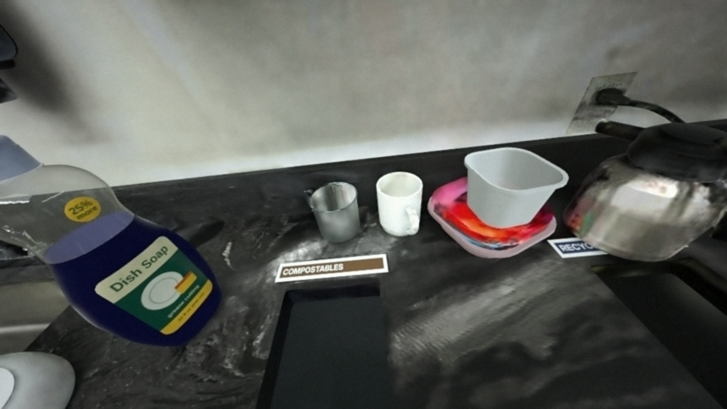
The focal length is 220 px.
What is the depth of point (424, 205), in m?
0.463
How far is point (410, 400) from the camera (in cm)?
23.2
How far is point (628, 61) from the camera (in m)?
0.340
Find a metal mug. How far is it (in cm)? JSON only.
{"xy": [336, 219], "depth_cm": 36.9}
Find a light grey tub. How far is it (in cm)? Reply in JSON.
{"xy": [501, 199], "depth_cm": 28.9}
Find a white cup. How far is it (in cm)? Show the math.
Position in the image: (394, 205)
Endpoints: (399, 171), (399, 236)
Span in pixels = 236 − 171 = 65 px
Actual span ≈ 11.5 cm
Distance = focal length × actual span / span in pixels = 220 × 11.5 / 65 = 38.9 cm
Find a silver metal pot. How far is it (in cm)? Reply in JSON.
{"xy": [673, 165], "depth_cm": 25.7}
